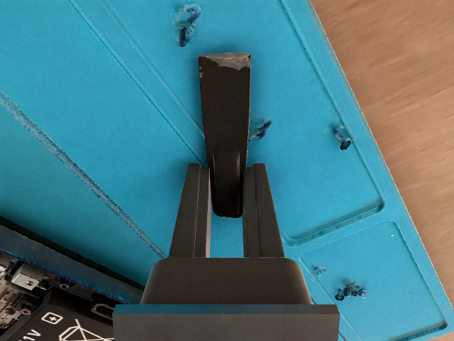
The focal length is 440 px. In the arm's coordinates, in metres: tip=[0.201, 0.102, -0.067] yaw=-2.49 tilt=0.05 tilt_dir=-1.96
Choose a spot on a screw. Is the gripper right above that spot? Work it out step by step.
Screw: at (343, 143)
Going straight down, the gripper lands at: (226, 182)
Gap right in the picture ≈ 0.039 m
Gap up in the picture ≈ 0.017 m
Picture right, in the arm's axes = (cos(yaw), sin(yaw)) = (cos(-2.49), sin(-2.49)) = (-0.795, -0.606)
Picture up, in the arm's axes = (-sin(yaw), cos(yaw)) = (0.606, -0.795)
Move = gap right × picture right + gap up × picture up = 0.039 × (-0.795, -0.606) + 0.017 × (0.606, -0.795) = (-0.021, -0.037) m
Goal = tip + move = (0.201, 0.102) + (-0.021, -0.037) = (0.180, 0.065) m
Distance to move = √((-0.021)² + (-0.037)²) = 0.043 m
Lined up (within 0.02 m)? 0.043 ≥ 0.02, so no
